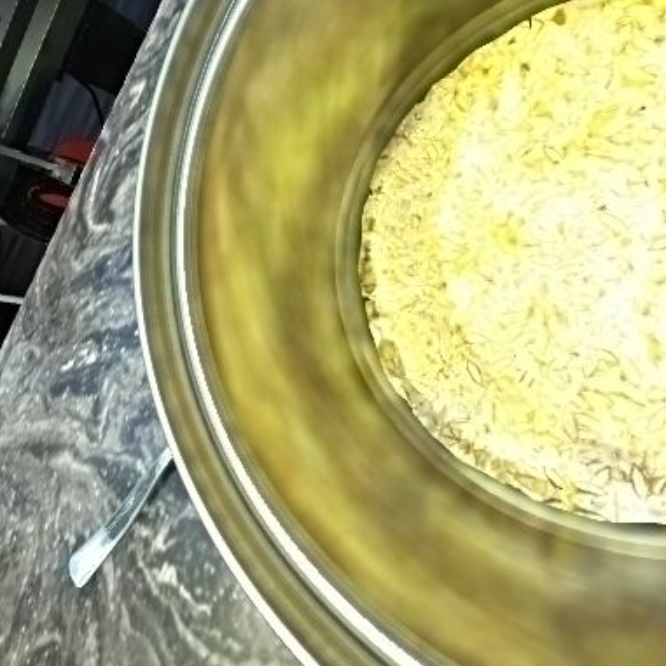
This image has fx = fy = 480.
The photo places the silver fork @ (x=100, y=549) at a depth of 25.4 centimetres.
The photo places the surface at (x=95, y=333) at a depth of 27.0 centimetres.
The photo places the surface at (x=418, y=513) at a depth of 12.1 centimetres.
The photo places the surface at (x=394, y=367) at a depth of 16.6 centimetres.
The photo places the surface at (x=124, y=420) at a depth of 25.4 centimetres.
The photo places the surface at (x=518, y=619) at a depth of 9.5 centimetres.
